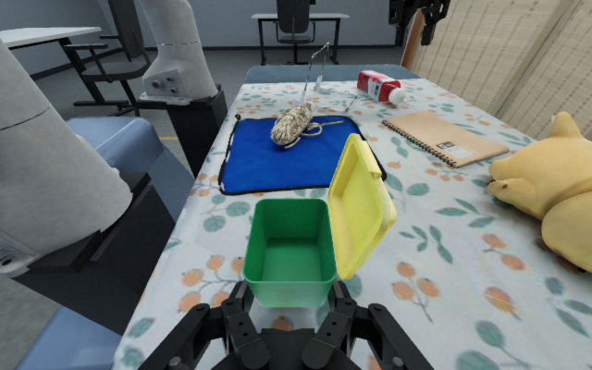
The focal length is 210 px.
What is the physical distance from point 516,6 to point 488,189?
934 millimetres

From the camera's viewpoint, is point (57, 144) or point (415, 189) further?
point (415, 189)

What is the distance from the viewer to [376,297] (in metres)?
0.23

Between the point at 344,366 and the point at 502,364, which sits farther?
the point at 502,364

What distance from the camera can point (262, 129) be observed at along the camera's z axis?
50.8cm

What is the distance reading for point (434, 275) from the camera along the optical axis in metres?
0.24

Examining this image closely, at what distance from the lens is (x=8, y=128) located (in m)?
0.20

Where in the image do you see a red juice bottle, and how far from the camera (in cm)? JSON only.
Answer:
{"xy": [377, 85], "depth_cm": 62.4}

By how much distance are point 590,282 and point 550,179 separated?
118 millimetres

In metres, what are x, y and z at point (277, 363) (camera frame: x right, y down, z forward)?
(-0.009, 0.085, 0.101)

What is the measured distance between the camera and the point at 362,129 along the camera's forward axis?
1.686 feet

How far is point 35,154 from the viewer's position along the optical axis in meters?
0.21

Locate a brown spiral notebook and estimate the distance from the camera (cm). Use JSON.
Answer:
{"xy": [416, 124], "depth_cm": 51.4}

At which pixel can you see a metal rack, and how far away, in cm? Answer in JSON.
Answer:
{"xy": [302, 99], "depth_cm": 60.3}

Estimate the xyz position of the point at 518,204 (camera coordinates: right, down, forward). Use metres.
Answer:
(0.303, 0.027, 0.290)

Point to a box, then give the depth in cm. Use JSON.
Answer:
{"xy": [303, 274], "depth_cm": 21.4}

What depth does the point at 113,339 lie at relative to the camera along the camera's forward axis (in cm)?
56.3

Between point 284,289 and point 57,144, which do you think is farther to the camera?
point 57,144

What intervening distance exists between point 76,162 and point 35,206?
5.8 centimetres

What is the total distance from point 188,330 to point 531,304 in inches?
12.71

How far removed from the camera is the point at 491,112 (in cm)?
90.8
